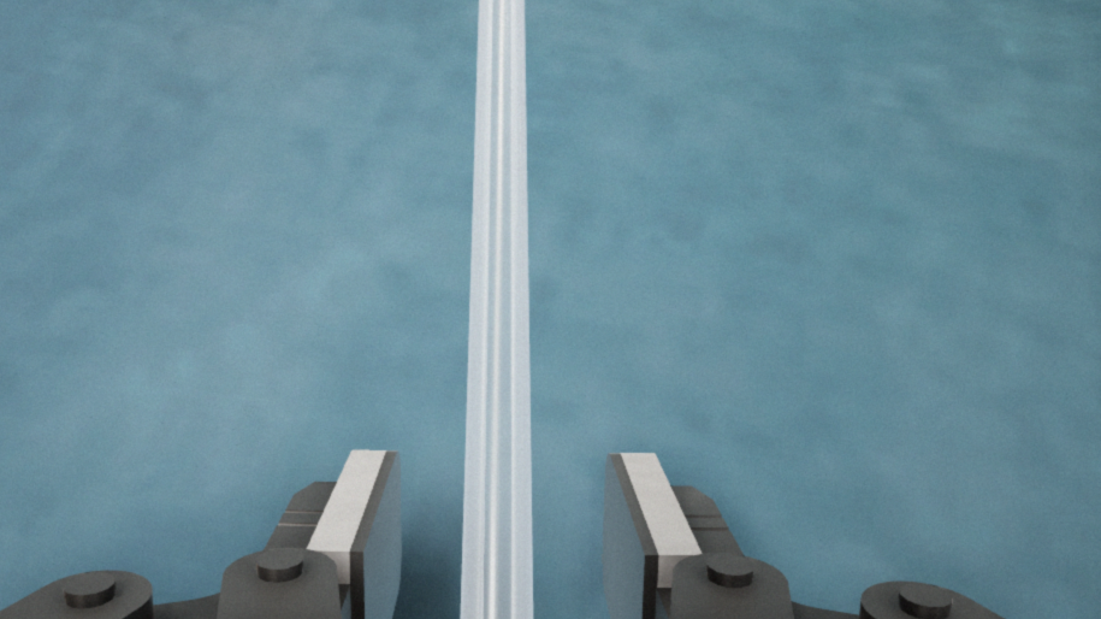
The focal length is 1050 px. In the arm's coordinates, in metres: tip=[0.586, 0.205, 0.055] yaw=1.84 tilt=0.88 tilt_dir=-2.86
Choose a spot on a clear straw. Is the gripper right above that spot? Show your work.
Clear straw: at (498, 89)
Going straight down, the gripper lands at: (502, 552)
Offset right in the image ~ -0.001 m
Offset up in the image ~ 0.105 m
Image right, in the arm's axes = (cos(yaw), sin(yaw)) = (cos(1.84), sin(1.84)) = (-0.266, 0.964)
Image up, in the arm's axes = (-sin(yaw), cos(yaw)) = (-0.964, -0.266)
Move = offset right * image right + offset up * image up = -0.001 * (-0.266, 0.964) + 0.105 * (-0.964, -0.266) = (-0.101, -0.029) m
Target = tip + move = (0.586, 0.205) + (-0.101, -0.029) = (0.485, 0.176) m
Distance to move = sqrt((-0.101)**2 + (-0.029)**2) = 0.105 m
Lined up (within 0.02 m)? 0.105 >= 0.02, so no
